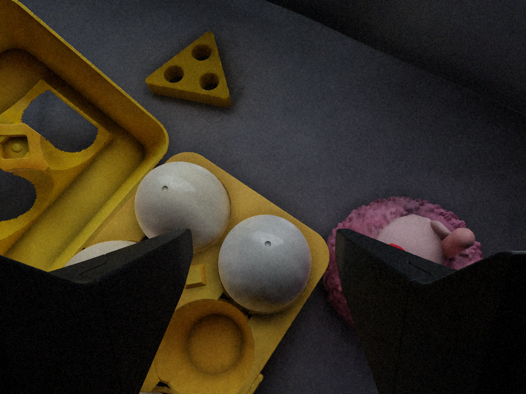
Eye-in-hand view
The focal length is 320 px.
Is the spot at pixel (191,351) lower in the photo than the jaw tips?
yes

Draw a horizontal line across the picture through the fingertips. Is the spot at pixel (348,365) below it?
yes

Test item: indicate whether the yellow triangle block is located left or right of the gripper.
left

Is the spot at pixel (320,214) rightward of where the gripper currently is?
yes

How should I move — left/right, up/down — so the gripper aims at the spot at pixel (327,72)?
right: 0.037m / up: 0.066m

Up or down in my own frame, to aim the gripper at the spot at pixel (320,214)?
down

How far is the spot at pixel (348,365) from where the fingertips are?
0.087m

